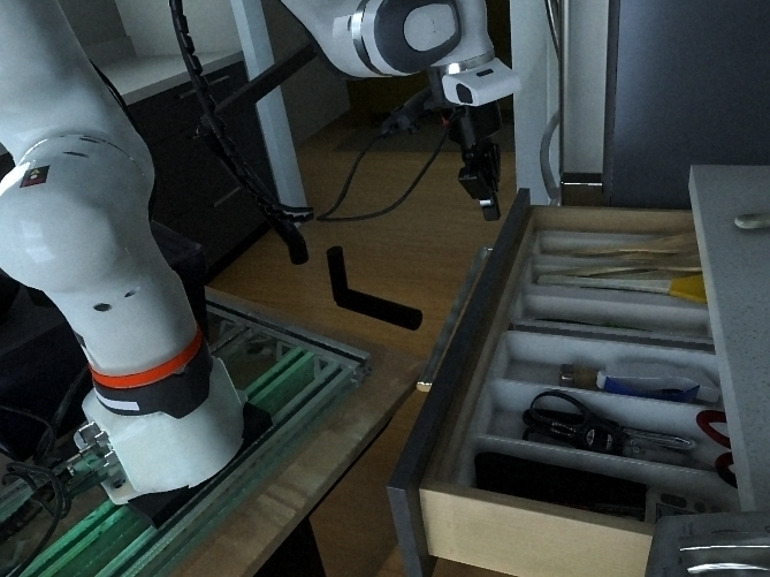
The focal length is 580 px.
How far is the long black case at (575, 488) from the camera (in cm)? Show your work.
True size ≈ 17.3 cm
Opposite edges: (475, 468), (645, 502)
Size in the image = √((645 − 475)² + (502 − 468)²) = 173 px
Depth = focal length × true size / size in the image = 580 × 17.3 / 173 = 58.0 cm
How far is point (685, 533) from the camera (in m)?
0.396
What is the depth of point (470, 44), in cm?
68.9
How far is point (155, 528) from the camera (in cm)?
61.8
